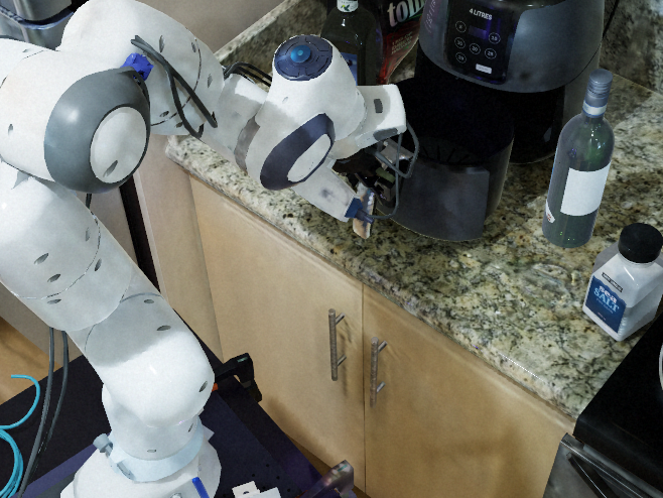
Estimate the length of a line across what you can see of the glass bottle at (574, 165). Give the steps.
Actual span ≈ 7.4 cm
Opposite edges: (554, 161), (607, 173)
Span in the image = √((607 − 554)² + (173 − 161)²) = 54 px
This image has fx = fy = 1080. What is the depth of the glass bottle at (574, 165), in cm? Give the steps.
Distance from the camera = focal length × actual span ÷ span in the image = 1080 × 7.4 ÷ 54 = 148.0 cm
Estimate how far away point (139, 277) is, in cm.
120.4
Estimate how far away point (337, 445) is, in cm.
222.7
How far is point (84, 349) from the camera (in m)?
1.196
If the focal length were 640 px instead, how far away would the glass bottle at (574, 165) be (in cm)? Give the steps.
Distance from the camera = focal length × actual span ÷ span in the image = 640 × 7.4 ÷ 54 = 87.7 cm
